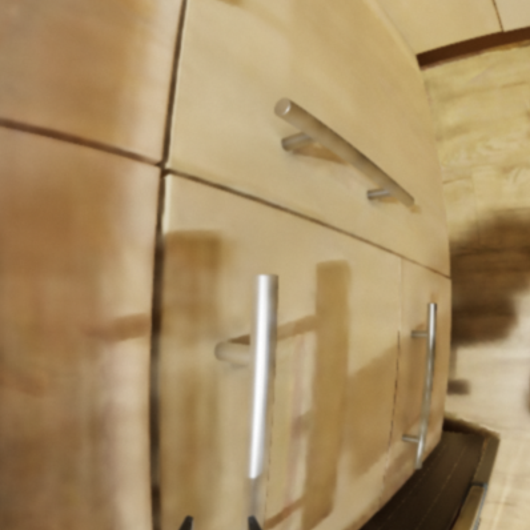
Operator: Left or right of the gripper: point (145, 28)?
Robot: Left.
Operator: From where the fingers are now, what move reaches point (272, 143)? Give all three directions.
Robot: Right by 3.3 centimeters; up by 19.5 centimeters; forward by 7.5 centimeters.
Operator: Determine the displacement, expressed in the gripper frame, that brings the fingertips to point (420, 370).
Robot: Right by 25.8 centimeters; up by 0.6 centimeters; forward by 28.0 centimeters.
